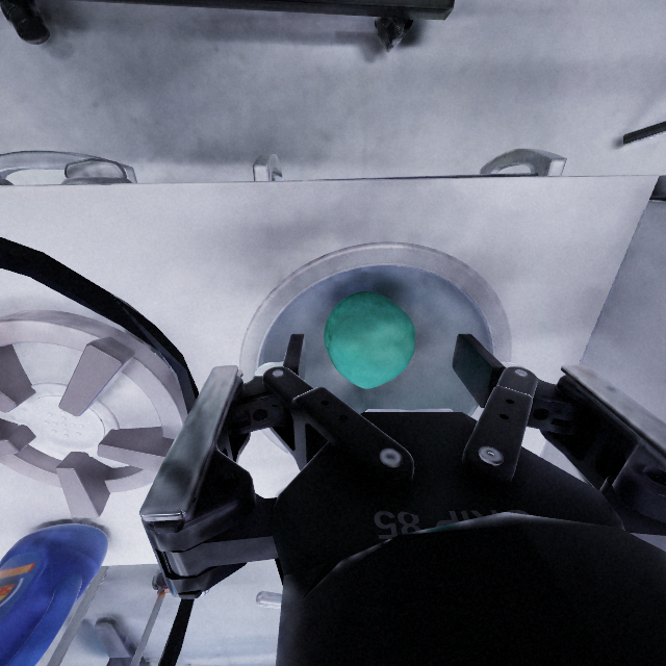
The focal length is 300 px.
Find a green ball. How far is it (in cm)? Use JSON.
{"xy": [355, 341], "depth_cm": 17.5}
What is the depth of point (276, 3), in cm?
36.6
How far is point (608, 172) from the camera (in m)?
0.522
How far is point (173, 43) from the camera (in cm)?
43.2
